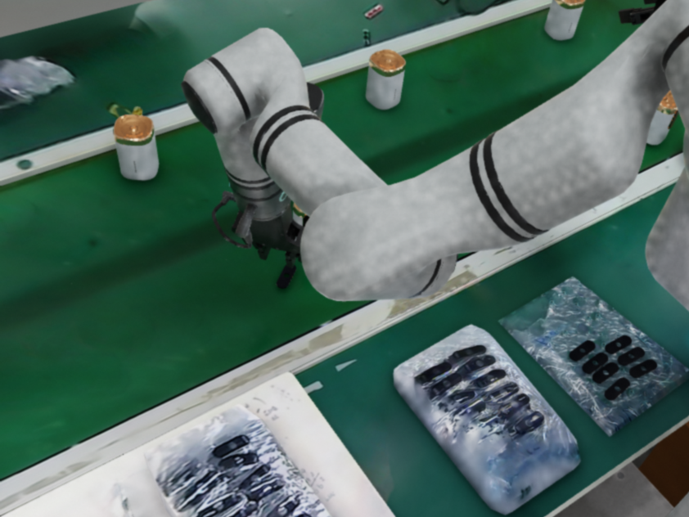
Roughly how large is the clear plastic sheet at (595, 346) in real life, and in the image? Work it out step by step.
Real size ≈ 20.0 cm
Edges: (543, 293), (652, 405)
Apparent size = √((652 - 543)² + (405 - 293)²) = 156 px
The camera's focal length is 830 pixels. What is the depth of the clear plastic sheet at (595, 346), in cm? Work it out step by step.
Distance = focal length × real size / apparent size = 830 × 20.0 / 156 = 106.4 cm
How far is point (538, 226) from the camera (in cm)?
50.8
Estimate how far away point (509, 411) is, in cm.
93.9
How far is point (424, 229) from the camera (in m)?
0.515
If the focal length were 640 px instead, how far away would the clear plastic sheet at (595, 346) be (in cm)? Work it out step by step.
Distance = focal length × real size / apparent size = 640 × 20.0 / 156 = 82.1 cm
